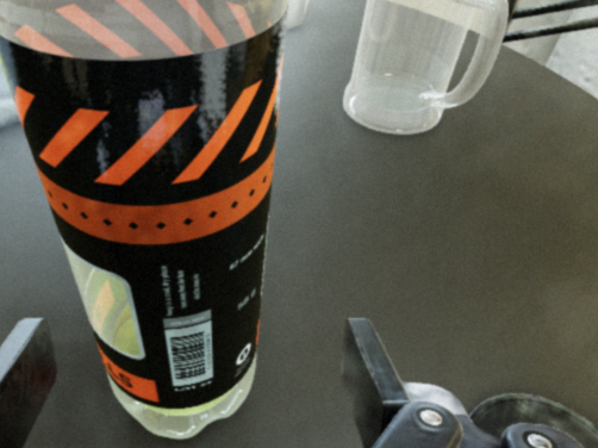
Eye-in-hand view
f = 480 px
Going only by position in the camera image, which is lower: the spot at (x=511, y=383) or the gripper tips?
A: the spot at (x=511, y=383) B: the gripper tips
A: the spot at (x=511, y=383)
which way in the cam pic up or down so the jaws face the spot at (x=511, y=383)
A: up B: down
B: down
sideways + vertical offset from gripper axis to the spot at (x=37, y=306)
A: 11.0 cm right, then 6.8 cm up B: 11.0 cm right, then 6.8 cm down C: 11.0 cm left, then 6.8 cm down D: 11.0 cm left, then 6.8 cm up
C: 11.0 cm left, then 6.8 cm down
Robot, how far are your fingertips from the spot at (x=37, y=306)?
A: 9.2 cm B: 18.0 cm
B: 18.0 cm
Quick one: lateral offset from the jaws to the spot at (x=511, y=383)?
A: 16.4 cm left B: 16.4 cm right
B: 16.4 cm right
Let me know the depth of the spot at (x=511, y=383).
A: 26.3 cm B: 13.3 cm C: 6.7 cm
A: 26.3 cm
